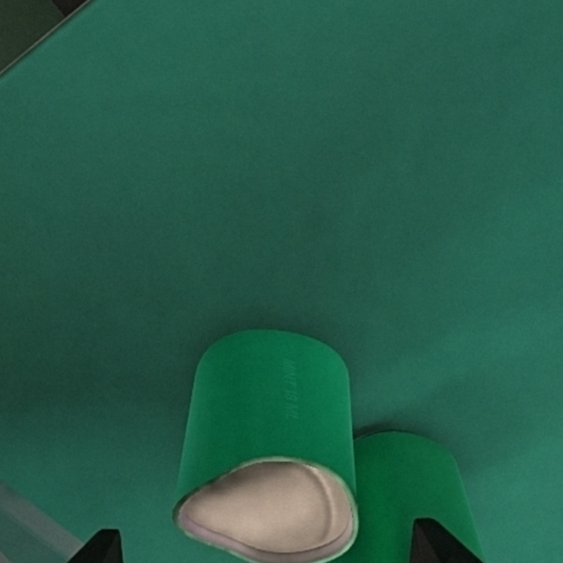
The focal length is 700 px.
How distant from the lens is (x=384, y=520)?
13.1 cm

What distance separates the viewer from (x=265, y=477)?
0.11 m

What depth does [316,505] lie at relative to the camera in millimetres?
117

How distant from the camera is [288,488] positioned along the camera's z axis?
4.50 inches

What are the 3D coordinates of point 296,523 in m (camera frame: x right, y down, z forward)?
(0.002, 0.041, 0.119)

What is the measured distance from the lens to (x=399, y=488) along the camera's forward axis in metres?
0.14

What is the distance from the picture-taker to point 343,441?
0.12m

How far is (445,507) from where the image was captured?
0.442ft

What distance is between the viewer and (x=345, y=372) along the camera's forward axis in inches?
5.32

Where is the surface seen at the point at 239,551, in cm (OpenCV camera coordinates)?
(-0.7, 4.6, 12.0)

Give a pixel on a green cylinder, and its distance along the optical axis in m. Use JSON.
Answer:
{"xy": [271, 477], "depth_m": 0.113}
